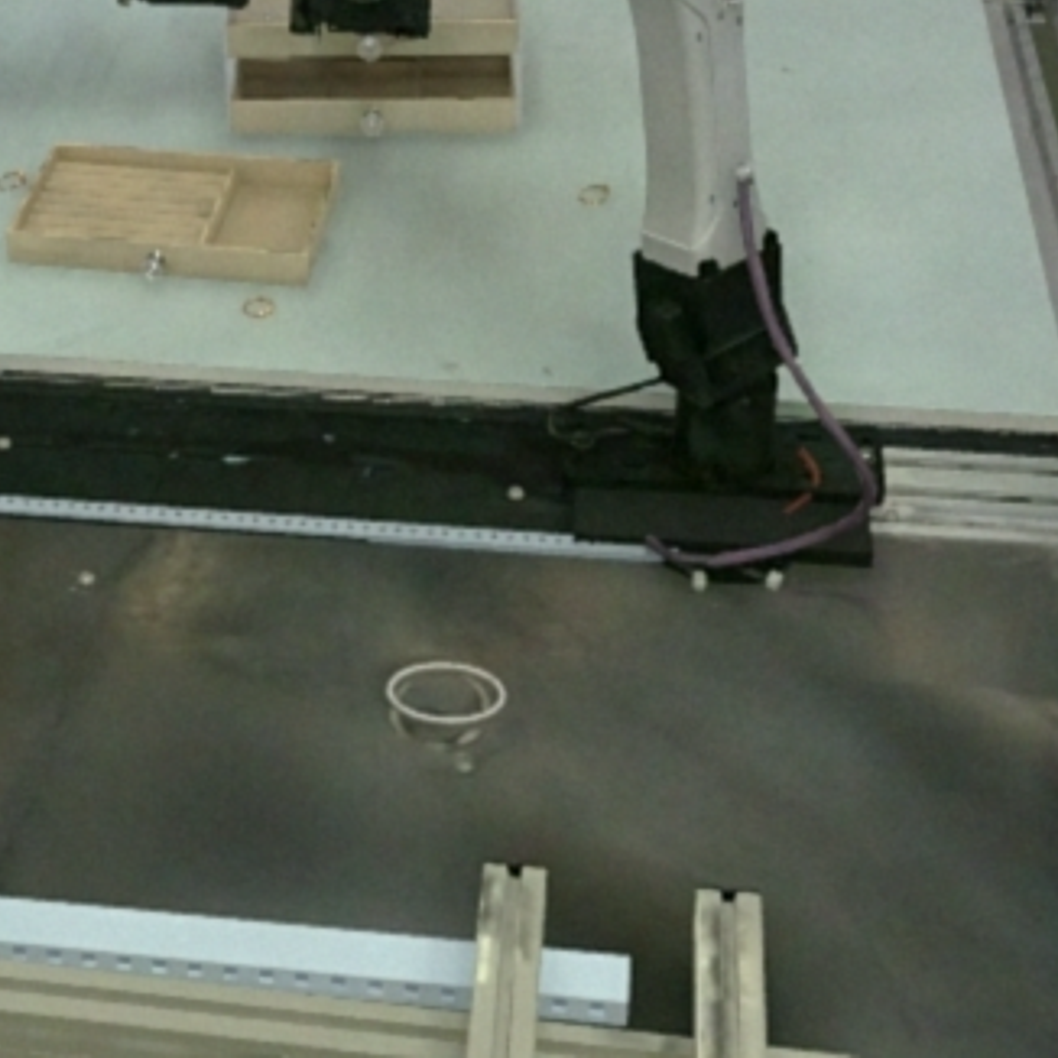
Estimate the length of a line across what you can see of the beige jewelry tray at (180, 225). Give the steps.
True span ≈ 23.8 cm
Edges: (20, 206), (327, 226)
Span in pixels = √((327 - 20)² + (226 - 206)²) = 308 px
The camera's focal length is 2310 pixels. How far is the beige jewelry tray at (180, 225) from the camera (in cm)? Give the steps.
Depth = focal length × true span / span in pixels = 2310 × 23.8 / 308 = 178.5 cm
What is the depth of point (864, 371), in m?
1.558
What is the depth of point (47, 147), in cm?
185.2
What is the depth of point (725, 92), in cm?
133.3
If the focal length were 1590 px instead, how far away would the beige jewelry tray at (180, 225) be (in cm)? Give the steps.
Depth = focal length × true span / span in pixels = 1590 × 23.8 / 308 = 122.9 cm
